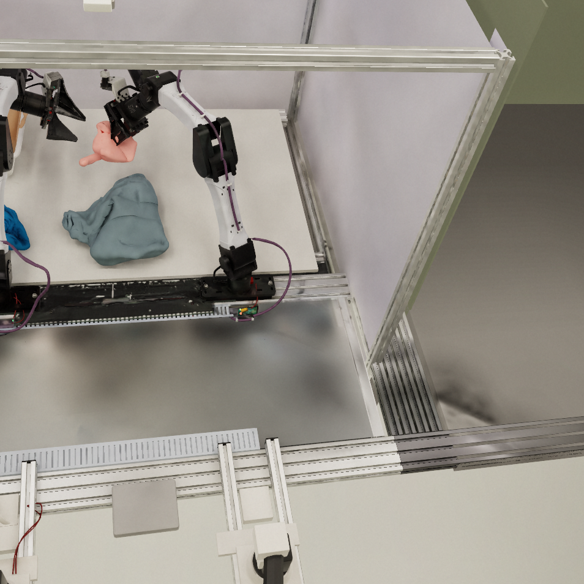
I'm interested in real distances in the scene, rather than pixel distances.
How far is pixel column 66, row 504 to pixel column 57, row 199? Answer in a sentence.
The straight-line distance between pixel column 66, row 504 and pixel column 57, row 199 is 3.0ft.
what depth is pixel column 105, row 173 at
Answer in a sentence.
From the viewpoint of this photo, pixel column 105, row 173 is 7.3ft away.
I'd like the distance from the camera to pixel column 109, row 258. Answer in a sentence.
The distance between the lens and pixel column 109, row 258 is 6.4ft.
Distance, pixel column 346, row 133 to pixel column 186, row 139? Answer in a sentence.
The straight-line distance between pixel column 346, row 133 and pixel column 186, row 139 is 1.9ft.
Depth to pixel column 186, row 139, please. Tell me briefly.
Pixel column 186, row 139 lies at roughly 7.7ft from the camera.
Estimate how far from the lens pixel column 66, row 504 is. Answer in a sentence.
The range from the camera to pixel column 66, row 504 is 5.2ft.
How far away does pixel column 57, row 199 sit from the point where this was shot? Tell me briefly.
The depth of pixel column 57, row 199 is 7.0ft.
